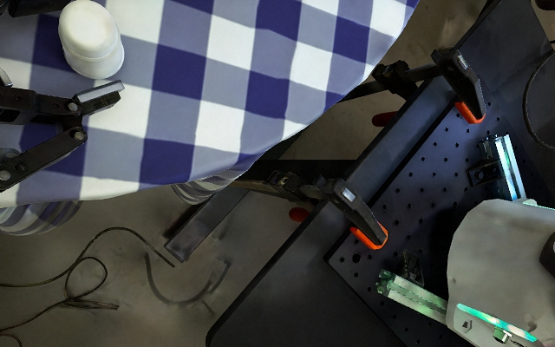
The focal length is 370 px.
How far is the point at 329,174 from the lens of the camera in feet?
2.06

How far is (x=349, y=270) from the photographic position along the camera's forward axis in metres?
0.39

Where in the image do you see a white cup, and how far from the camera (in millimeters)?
[101,59], 259 millimeters

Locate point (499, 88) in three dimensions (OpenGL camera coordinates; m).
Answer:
(0.297, 0.113, -0.487)

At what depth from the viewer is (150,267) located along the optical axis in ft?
3.40

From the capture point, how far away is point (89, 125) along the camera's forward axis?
30.1 cm

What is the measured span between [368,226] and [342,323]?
119mm

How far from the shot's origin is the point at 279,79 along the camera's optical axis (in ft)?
1.20

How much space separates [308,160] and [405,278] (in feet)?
1.27

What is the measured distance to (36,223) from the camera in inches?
17.71

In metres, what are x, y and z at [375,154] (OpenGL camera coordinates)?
(0.109, 0.021, -0.409)

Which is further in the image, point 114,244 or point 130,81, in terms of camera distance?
point 114,244

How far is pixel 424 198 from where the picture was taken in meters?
0.42

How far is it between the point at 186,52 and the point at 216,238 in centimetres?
84.5

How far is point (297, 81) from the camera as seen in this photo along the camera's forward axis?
0.37 meters

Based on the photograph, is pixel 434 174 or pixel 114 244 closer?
pixel 434 174

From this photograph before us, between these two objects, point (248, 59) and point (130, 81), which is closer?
point (130, 81)

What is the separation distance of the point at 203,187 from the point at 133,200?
22.90 inches

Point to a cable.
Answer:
(525,121)
